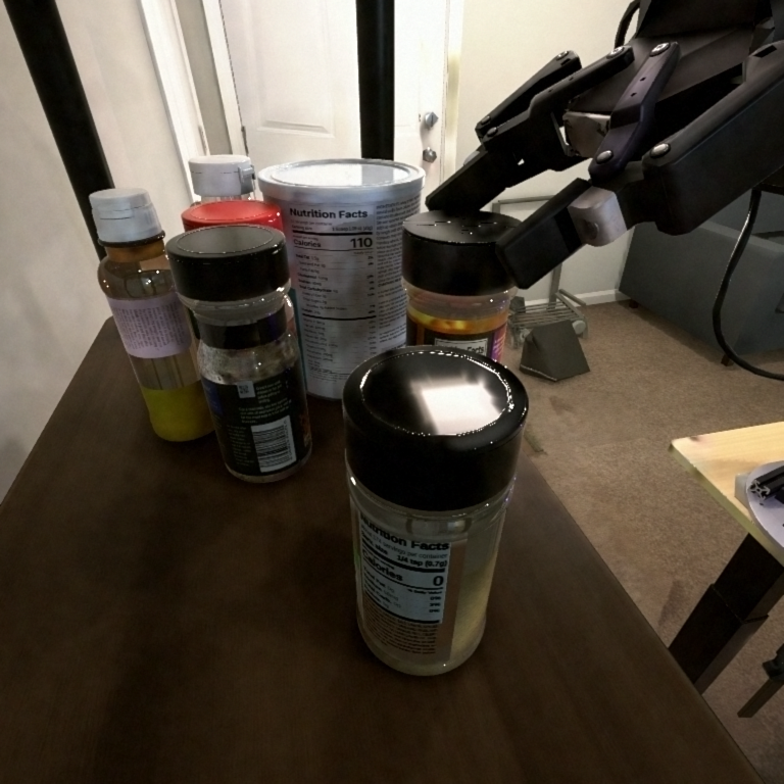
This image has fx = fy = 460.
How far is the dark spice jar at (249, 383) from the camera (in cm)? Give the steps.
True size ≈ 4.9 cm
Edge pixels: (204, 389), (303, 376)
Apparent size = √((303 − 204)² + (389 − 376)²) = 100 px
Depth = focal length × true size / apparent size = 460 × 4.9 / 100 = 22.5 cm
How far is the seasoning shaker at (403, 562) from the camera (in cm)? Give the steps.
True size ≈ 4.8 cm
Edge pixels: (354, 559), (493, 570)
Apparent size = √((493 − 354)² + (570 − 559)²) = 139 px
Depth = focal length × true size / apparent size = 460 × 4.8 / 139 = 15.9 cm
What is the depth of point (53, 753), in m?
0.160
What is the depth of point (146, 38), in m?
1.200
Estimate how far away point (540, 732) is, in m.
0.165
